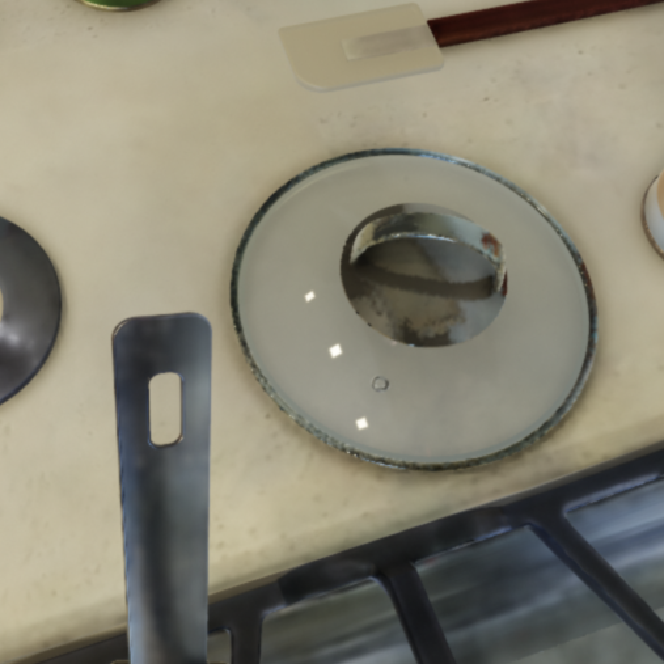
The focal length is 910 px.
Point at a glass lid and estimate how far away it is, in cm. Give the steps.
Location: (371, 282)
Edge pixels: (237, 251), (590, 368)
Span in the image = √((590 - 237)² + (368 - 251)²) = 372 px
True span ≈ 17.6 cm
Distance from the camera = focal length × true span / span in the image = 910 × 17.6 / 372 = 43.1 cm
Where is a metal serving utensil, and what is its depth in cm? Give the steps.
Location: (168, 655)
Edge pixels: (123, 552), (208, 552)
Span in the image = 208 - 123 = 85 px
True span ≈ 1.8 cm
Distance from the camera = focal length × true span / span in the image = 910 × 1.8 / 85 = 19.3 cm
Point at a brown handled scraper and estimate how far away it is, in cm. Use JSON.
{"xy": [339, 41], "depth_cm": 50.6}
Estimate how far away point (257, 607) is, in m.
0.34
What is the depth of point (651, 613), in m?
0.34
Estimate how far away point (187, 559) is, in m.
0.18
